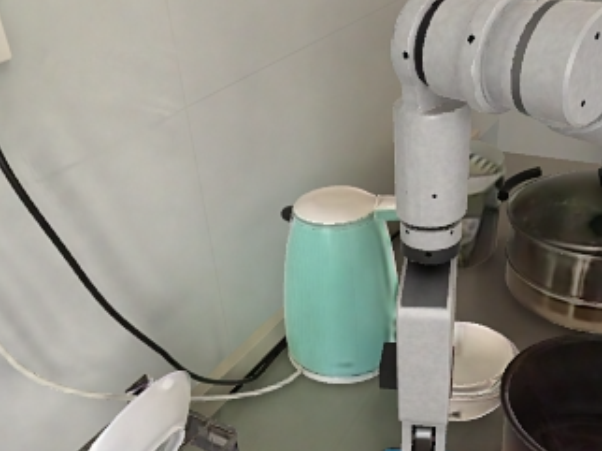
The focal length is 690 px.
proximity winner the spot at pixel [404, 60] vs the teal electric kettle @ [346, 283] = The spot at pixel [404, 60].
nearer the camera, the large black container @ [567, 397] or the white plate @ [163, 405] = The white plate.
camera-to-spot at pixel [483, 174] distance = 1079 millimetres.
